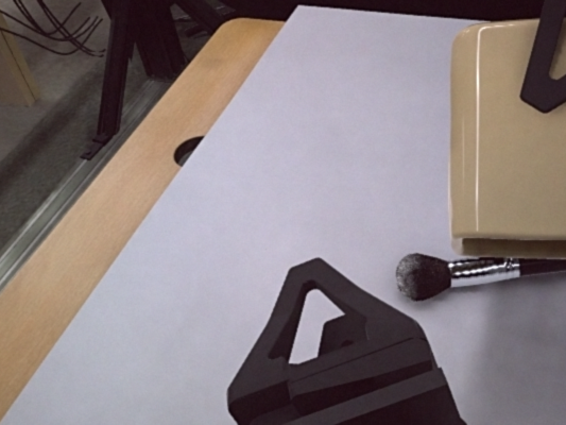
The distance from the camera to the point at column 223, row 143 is 65.7 cm.
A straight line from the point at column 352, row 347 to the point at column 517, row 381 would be 27.2 cm long.
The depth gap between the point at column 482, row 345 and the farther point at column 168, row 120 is 27.0 cm.
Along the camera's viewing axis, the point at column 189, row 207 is 60.2 cm out.
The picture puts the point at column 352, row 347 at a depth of 21.4 cm.
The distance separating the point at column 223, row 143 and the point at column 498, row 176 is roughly 38.4 cm.
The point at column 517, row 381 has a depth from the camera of 44.2 cm.
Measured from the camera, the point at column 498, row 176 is 31.0 cm away.
